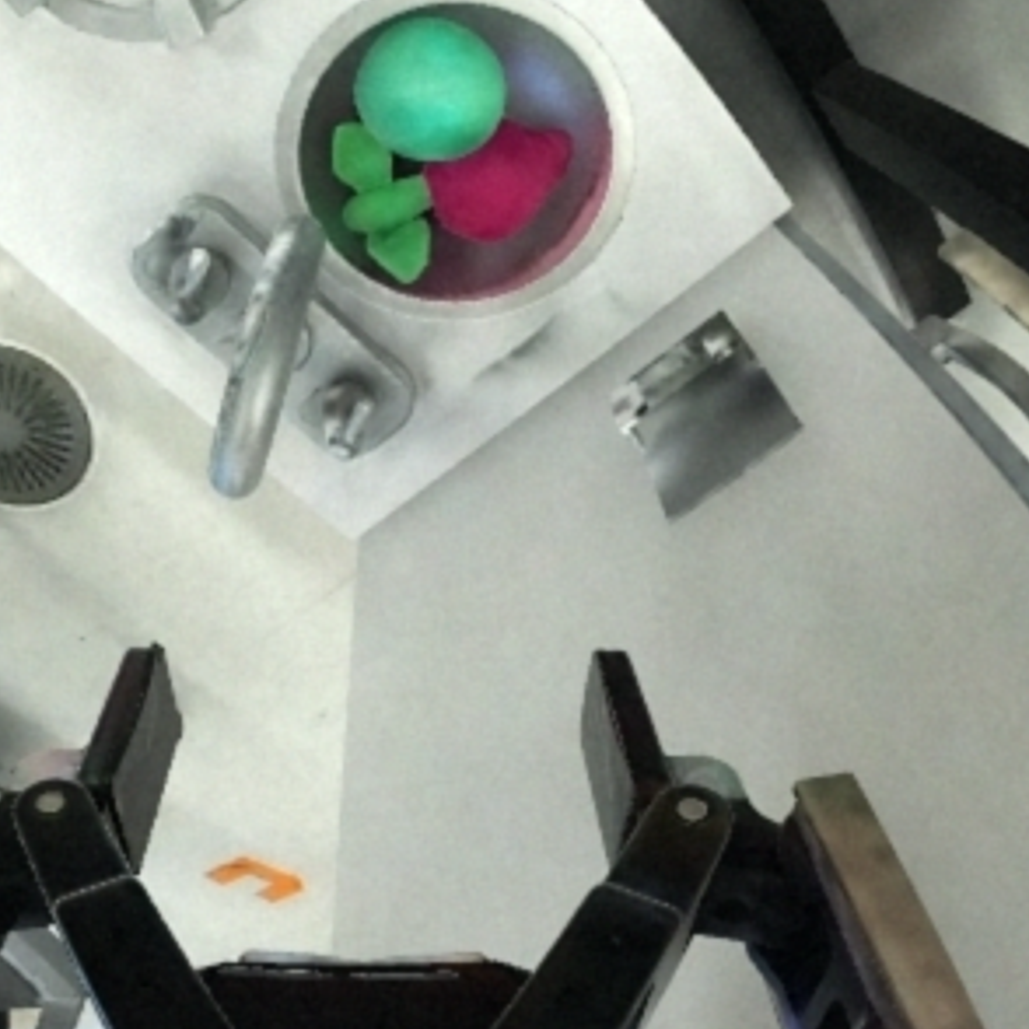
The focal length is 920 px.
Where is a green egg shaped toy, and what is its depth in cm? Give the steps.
Location: (425, 113)
Edge pixels: (353, 89), (504, 89)
Size in pixels = 504 - 353 = 151 px
Actual size: about 6.5 cm
Depth = focal length * actual size / size in pixels = 920 * 6.5 / 151 = 39.6 cm
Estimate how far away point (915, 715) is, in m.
0.213
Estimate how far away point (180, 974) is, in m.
0.087
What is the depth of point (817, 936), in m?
0.108
